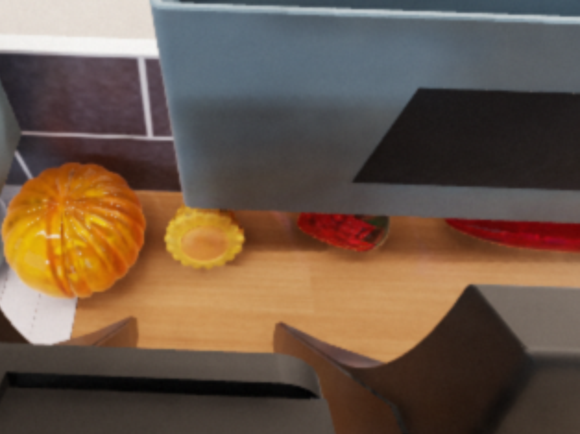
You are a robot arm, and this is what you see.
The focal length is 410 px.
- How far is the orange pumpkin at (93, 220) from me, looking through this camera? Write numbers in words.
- One hundred sixty-two millimetres.
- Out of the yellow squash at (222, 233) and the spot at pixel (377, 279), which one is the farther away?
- The spot at pixel (377, 279).
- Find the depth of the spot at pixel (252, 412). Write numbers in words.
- Thirty-eight millimetres.
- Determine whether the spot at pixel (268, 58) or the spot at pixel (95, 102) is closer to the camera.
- The spot at pixel (268, 58).
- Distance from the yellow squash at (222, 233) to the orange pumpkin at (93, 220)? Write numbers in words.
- Sixty-one millimetres.
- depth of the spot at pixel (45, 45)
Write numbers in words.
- One hundred thirty-one millimetres.
